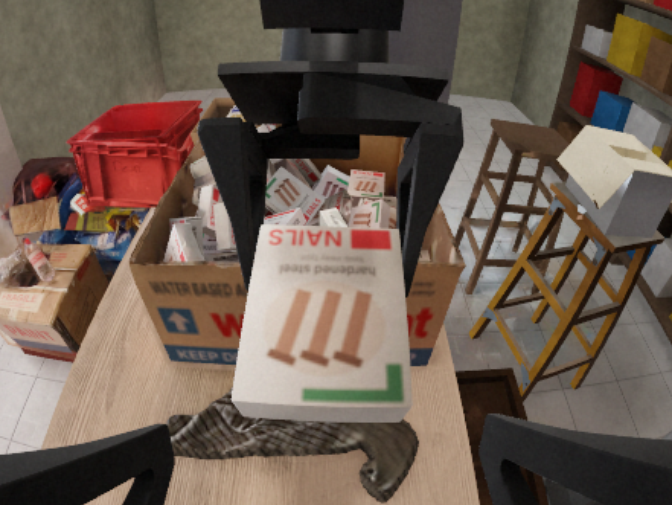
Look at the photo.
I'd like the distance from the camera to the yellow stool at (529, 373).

4.0 ft

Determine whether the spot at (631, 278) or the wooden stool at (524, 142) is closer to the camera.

the spot at (631, 278)

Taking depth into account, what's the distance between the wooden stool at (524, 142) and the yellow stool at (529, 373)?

2.8 ft

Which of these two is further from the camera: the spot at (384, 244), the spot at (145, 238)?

the spot at (145, 238)

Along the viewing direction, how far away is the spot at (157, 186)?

4.4 ft

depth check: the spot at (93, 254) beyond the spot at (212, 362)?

yes

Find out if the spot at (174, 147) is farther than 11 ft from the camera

no

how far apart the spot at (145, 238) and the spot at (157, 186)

3.2 ft

